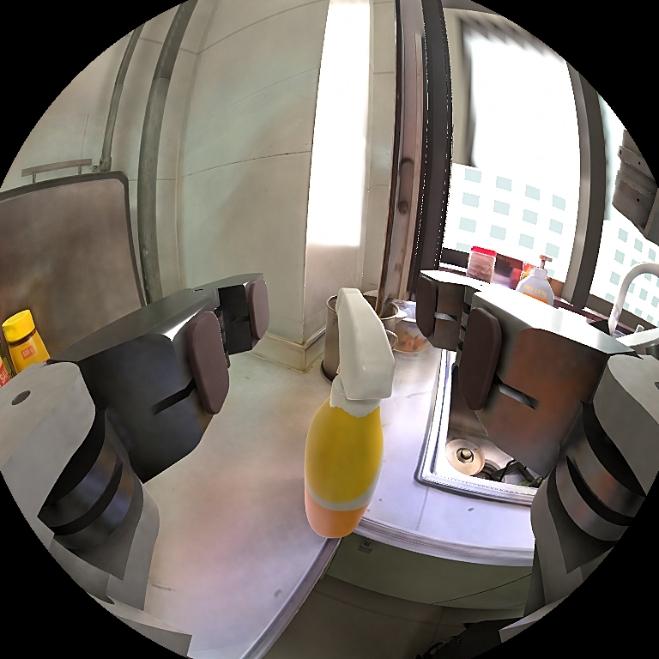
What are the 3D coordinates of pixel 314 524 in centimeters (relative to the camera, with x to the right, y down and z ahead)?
(-1.4, 18.7, 18.4)

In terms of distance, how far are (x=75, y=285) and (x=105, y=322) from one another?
0.09 m

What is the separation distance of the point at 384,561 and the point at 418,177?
615 millimetres

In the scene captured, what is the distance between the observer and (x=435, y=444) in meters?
0.32

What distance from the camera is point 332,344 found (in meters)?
0.43

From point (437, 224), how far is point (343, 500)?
0.28 metres

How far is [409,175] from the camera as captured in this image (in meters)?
0.23

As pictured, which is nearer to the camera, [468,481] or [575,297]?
[468,481]

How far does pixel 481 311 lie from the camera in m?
0.06

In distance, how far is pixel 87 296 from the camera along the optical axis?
11.02 inches

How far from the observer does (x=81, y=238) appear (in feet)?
0.82

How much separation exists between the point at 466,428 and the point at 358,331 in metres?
0.67

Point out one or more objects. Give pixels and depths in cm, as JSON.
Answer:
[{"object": "yellow-orange spray bottle", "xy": [351, 447], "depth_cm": 13.6}]

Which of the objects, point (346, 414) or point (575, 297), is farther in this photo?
point (575, 297)

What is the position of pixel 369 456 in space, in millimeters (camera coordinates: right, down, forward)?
(25, 79, 138)

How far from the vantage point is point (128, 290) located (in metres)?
0.36

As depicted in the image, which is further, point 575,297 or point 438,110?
point 575,297

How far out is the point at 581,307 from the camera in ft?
1.65
